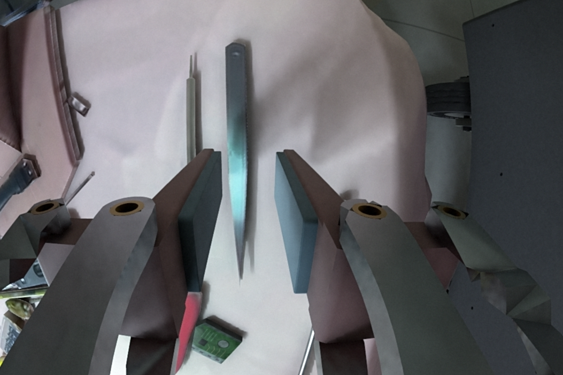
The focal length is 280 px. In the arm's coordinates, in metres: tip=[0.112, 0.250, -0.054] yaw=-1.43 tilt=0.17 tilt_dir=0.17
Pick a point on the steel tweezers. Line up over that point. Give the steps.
Steel tweezers: at (239, 201)
Where the gripper would land: (248, 170)
Error right in the picture: about -0.004 m
Error up in the picture: about -0.014 m
Picture right, in the arm's axes = (cos(yaw), sin(yaw)) = (cos(-1.43), sin(-1.43)) = (0.140, -0.990)
Picture up, in the arm's axes = (-sin(yaw), cos(yaw)) = (0.990, 0.140)
Move = error right * picture right + error up * picture up = -0.004 * (0.140, -0.990) + (-0.014) * (0.990, 0.140) = (-0.014, 0.002) m
Target = tip + move = (0.112, 0.250) + (-0.014, 0.002) = (0.098, 0.252) m
Length of the move = sqrt((-0.014)^2 + 0.002^2) = 0.014 m
Lined up to begin with (within 0.02 m)? 0.014 < 0.02, so yes
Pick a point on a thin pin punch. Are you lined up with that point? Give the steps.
Thin pin punch: at (191, 130)
Where the gripper would land: (248, 170)
Error right in the picture: about -0.026 m
Error up in the picture: about 0.019 m
Picture right, in the arm's axes = (cos(yaw), sin(yaw)) = (cos(-1.43), sin(-1.43)) = (0.140, -0.990)
Picture up, in the arm's axes = (-sin(yaw), cos(yaw)) = (0.990, 0.140)
Move = error right * picture right + error up * picture up = -0.026 * (0.140, -0.990) + 0.019 * (0.990, 0.140) = (0.015, 0.028) m
Target = tip + move = (0.112, 0.250) + (0.015, 0.028) = (0.127, 0.278) m
Length of the move = sqrt(0.015^2 + 0.028^2) = 0.032 m
Lined up (within 0.02 m)? 0.032 >= 0.02, so no
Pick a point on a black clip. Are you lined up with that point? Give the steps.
Black clip: at (3, 195)
Where the gripper would land: (248, 170)
Error right in the picture: about -0.148 m
Error up in the picture: about -0.009 m
Picture right, in the arm's axes = (cos(yaw), sin(yaw)) = (cos(-1.43), sin(-1.43)) = (0.140, -0.990)
Picture up, in the arm's axes = (-sin(yaw), cos(yaw)) = (0.990, 0.140)
Move = error right * picture right + error up * picture up = -0.148 * (0.140, -0.990) + (-0.009) * (0.990, 0.140) = (-0.030, 0.145) m
Target = tip + move = (0.112, 0.250) + (-0.030, 0.145) = (0.082, 0.395) m
Length of the move = sqrt((-0.030)^2 + 0.145^2) = 0.148 m
Lined up (within 0.02 m)? 0.148 >= 0.02, so no
